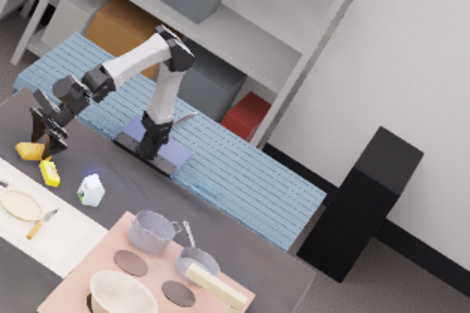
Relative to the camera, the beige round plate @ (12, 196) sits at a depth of 436cm.
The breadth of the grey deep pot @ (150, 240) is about 12cm.
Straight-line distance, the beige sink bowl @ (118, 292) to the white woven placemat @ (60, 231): 29cm.
